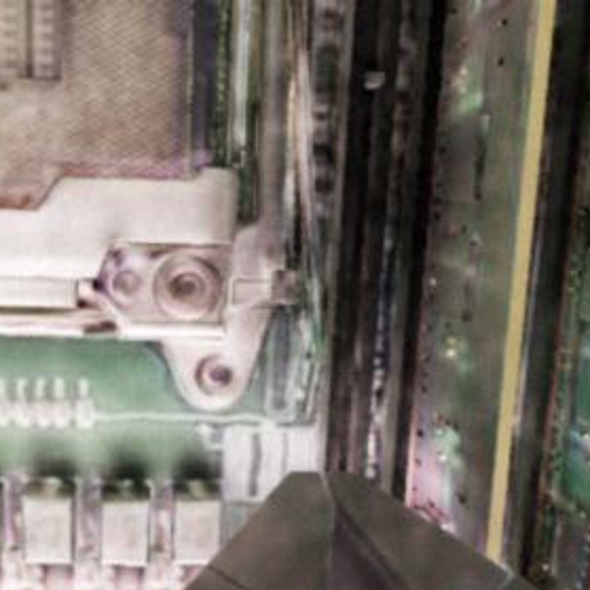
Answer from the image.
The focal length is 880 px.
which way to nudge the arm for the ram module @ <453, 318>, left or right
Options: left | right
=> right
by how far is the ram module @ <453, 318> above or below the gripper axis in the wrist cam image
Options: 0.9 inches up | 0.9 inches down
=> 0.9 inches up
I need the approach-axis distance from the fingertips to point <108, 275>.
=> 0.6 inches
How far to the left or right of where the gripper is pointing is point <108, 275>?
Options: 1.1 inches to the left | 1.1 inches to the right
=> 1.1 inches to the left
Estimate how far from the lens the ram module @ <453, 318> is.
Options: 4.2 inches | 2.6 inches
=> 4.2 inches
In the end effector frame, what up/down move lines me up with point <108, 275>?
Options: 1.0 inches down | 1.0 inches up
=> 1.0 inches up
